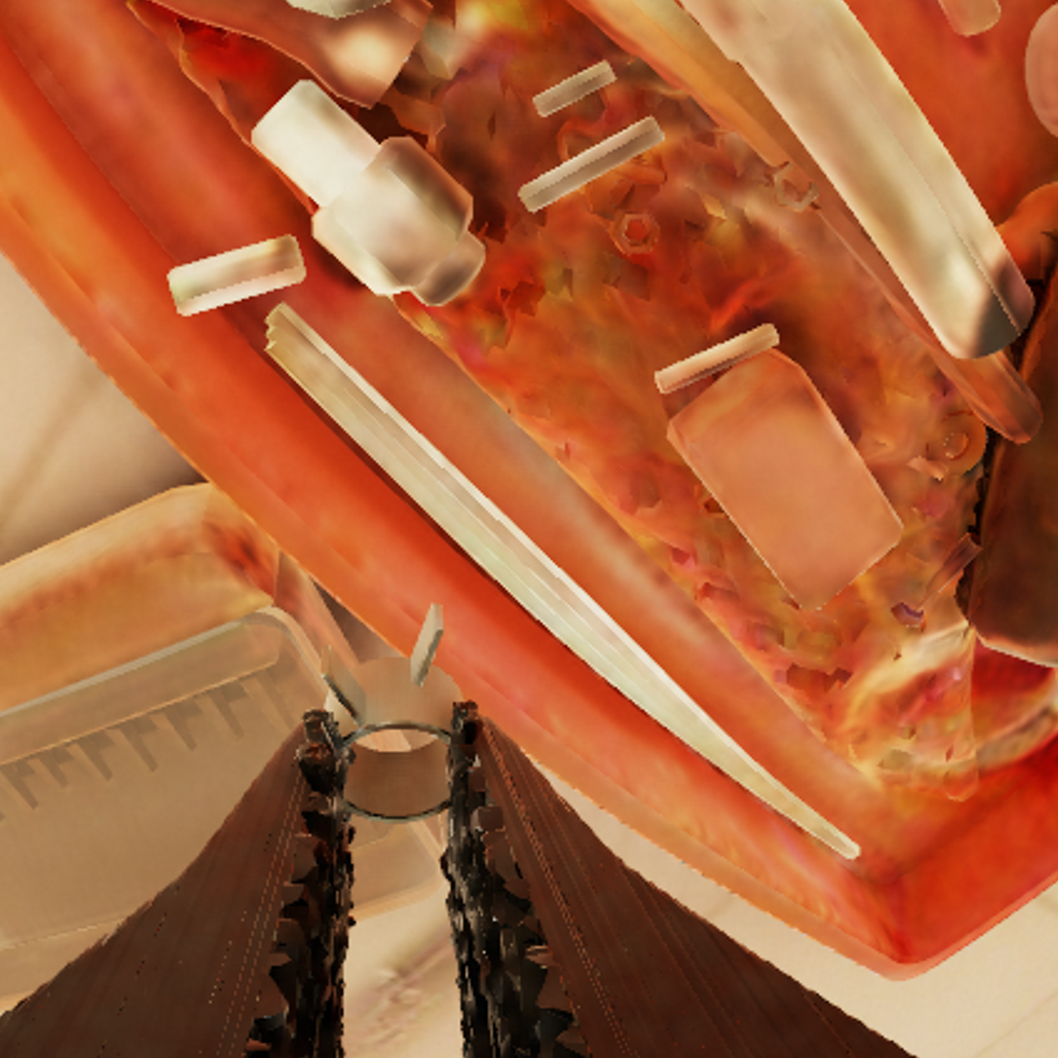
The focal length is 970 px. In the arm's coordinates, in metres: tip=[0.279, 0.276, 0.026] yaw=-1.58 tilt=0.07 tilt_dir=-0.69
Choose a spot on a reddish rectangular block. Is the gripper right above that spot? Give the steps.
Reddish rectangular block: at (770, 484)
Where the gripper would land: (369, 462)
Error right in the picture ≈ 0.059 m
Error up in the picture ≈ 0.010 m (measured in the arm's xy plane; from this camera angle, the point appears below the landing spot)
Picture right, in the arm's axes = (cos(yaw), sin(yaw)) = (cos(-1.58), sin(-1.58)) = (-0.009, -1.000)
Picture up, in the arm's axes = (-sin(yaw), cos(yaw)) = (1.000, -0.009)
Move = error right × picture right + error up × picture up = 0.059 × (-0.009, -1.000) + 0.010 × (1.000, -0.009) = (0.009, -0.059) m
New position = tip + move = (0.279, 0.276) + (0.009, -0.059) = (0.288, 0.217) m
Length of the move = √(0.009² + (-0.059)²) = 0.060 m
Lined up (within 0.02 m)? 0.060 ≥ 0.02, so no
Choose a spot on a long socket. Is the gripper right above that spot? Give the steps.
Long socket: at (889, 180)
Where the gripper would land: (369, 462)
Error right in the picture ≈ 0.062 m
Error up in the picture ≈ 0.058 m
Picture right, in the arm's axes = (cos(yaw), sin(yaw)) = (cos(-1.58), sin(-1.58)) = (-0.009, -1.000)
Picture up, in the arm's axes = (-sin(yaw), cos(yaw)) = (1.000, -0.009)
Move = error right × picture right + error up × picture up = 0.062 × (-0.009, -1.000) + 0.058 × (1.000, -0.009) = (0.057, -0.063) m
New position = tip + move = (0.279, 0.276) + (0.057, -0.063) = (0.336, 0.213) m
Length of the move = √(0.057² + (-0.063)²) = 0.085 m
Lined up (within 0.02 m)? 0.085 ≥ 0.02, so no
